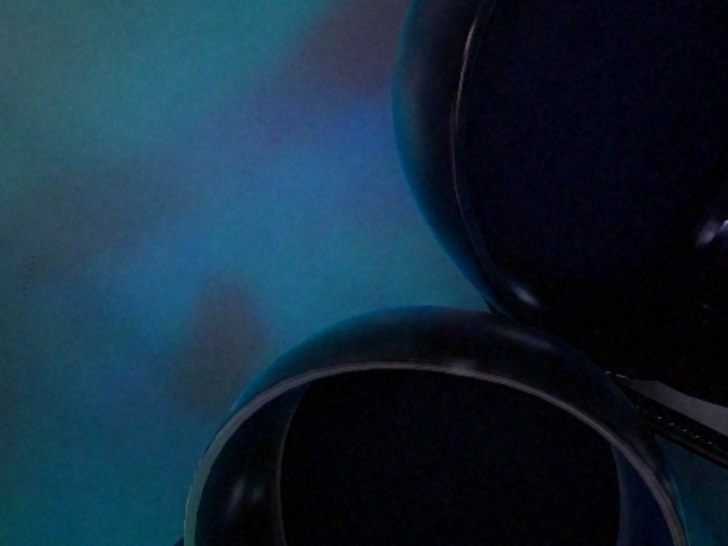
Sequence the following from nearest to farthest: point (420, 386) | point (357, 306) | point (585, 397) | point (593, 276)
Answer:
1. point (585, 397)
2. point (420, 386)
3. point (593, 276)
4. point (357, 306)

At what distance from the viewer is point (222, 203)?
9.68 inches

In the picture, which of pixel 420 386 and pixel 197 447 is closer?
pixel 420 386

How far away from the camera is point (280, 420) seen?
165mm

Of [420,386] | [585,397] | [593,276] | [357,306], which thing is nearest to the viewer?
[585,397]

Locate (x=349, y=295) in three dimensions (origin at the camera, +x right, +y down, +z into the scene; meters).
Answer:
(-0.003, 0.005, 0.233)

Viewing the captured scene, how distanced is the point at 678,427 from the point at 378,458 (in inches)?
1.97

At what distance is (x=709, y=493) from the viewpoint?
0.203 meters

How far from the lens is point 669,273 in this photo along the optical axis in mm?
189

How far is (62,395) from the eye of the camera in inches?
10.09

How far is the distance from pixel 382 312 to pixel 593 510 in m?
0.051

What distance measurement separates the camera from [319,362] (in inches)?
5.21

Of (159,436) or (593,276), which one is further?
(159,436)

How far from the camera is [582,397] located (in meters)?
0.129

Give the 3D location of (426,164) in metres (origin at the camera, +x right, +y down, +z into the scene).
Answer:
(0.008, -0.014, 0.131)

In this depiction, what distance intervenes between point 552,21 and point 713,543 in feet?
0.344

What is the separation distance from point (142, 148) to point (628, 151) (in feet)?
0.424

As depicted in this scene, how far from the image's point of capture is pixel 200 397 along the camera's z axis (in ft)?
0.798

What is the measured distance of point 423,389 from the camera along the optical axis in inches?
6.16

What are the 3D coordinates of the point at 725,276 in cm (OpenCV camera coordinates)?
(6.2, 0.1, 17.6)

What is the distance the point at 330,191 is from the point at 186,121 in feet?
0.140

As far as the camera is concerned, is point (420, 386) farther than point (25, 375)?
No

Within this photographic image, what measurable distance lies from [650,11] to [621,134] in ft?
0.066
